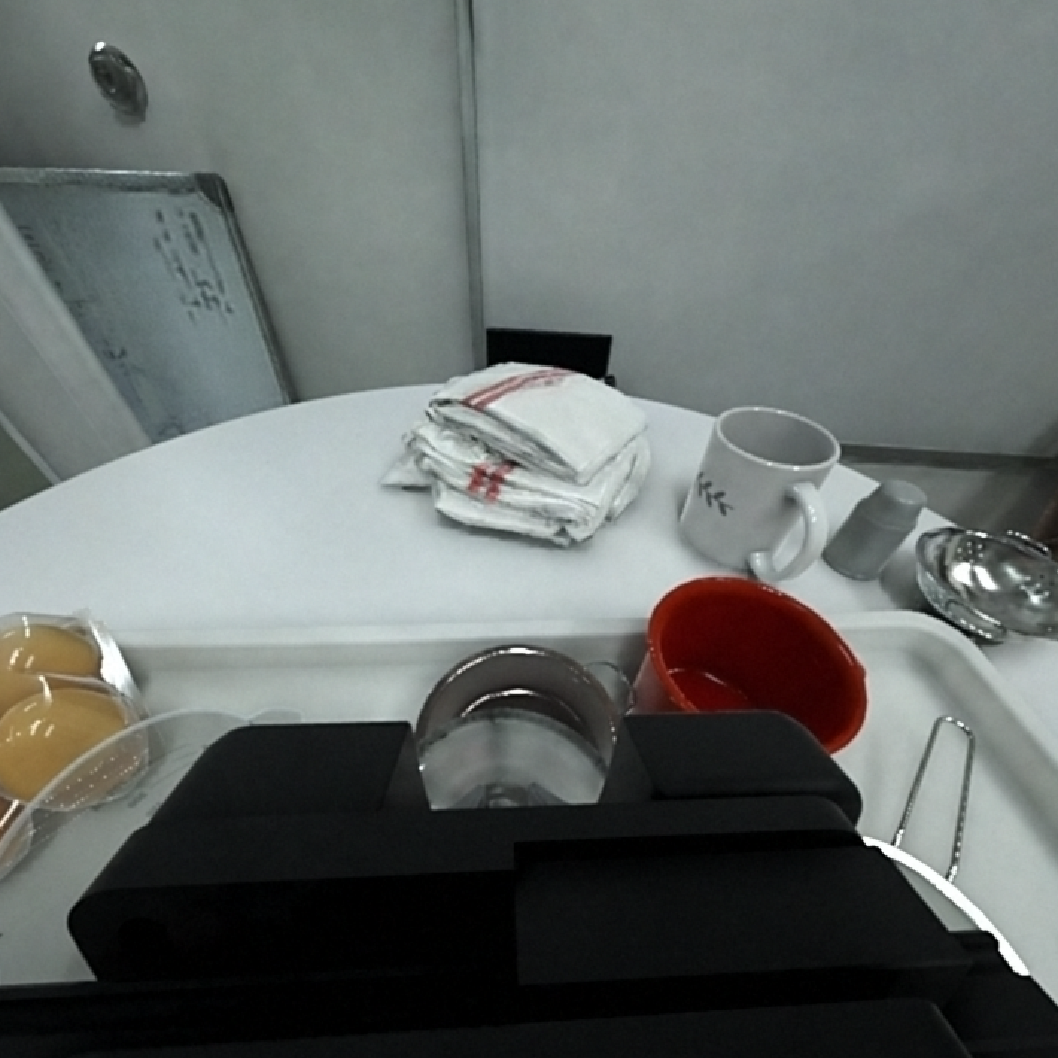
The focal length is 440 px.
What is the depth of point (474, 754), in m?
0.163
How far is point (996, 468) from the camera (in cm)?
82.0
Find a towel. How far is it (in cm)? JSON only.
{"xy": [586, 412], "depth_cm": 36.7}
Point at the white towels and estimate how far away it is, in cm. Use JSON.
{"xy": [434, 459], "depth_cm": 35.7}
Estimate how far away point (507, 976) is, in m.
0.032
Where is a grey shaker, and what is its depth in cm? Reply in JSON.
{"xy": [859, 555], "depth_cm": 33.5}
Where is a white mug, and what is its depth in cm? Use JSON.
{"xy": [774, 491], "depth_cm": 29.3}
